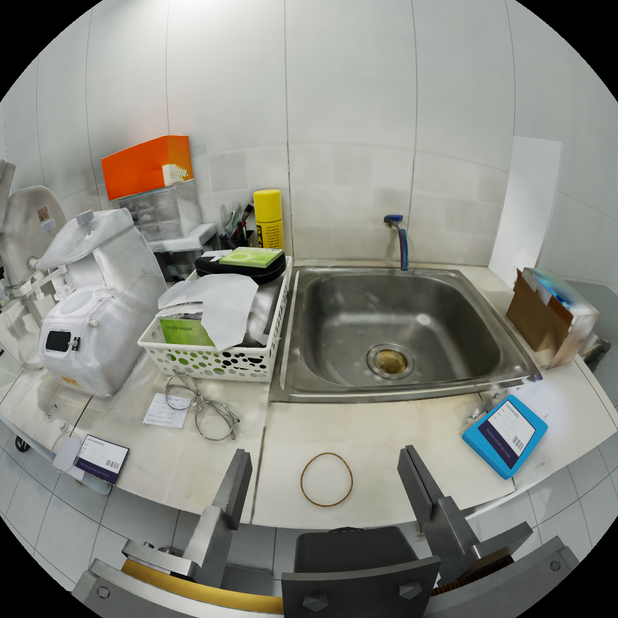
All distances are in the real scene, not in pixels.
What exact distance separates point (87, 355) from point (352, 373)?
498 mm

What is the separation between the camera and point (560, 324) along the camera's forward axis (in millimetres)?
289

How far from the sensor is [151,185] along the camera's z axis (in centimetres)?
46.1

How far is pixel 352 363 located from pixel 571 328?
46.4cm

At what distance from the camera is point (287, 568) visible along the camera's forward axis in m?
0.617

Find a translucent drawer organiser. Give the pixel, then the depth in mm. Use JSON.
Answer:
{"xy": [163, 203], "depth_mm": 493}

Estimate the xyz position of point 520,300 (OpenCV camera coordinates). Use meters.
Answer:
(0.433, -0.018, 0.399)

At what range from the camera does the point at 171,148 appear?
1.401 feet

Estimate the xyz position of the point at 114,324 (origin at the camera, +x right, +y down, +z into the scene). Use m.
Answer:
(-0.302, 0.024, 0.319)

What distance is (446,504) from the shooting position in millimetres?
71

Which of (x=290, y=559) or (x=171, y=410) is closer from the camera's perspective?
(x=171, y=410)

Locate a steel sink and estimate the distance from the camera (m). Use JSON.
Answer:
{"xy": [385, 353], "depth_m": 0.610}

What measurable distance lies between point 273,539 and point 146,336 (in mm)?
973

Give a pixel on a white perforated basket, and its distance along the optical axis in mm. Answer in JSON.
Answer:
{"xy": [161, 361], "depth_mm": 353}

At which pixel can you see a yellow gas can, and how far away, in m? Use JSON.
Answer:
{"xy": [271, 212], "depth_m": 0.554}

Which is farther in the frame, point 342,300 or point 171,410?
point 342,300

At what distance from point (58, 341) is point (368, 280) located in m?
0.699

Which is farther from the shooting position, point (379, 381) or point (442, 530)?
point (379, 381)

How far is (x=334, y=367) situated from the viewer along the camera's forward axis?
0.553 meters

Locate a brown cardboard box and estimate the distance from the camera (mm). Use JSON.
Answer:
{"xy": [543, 294], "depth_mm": 333}

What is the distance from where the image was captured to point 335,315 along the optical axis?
0.676 metres

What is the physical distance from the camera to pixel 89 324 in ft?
0.882
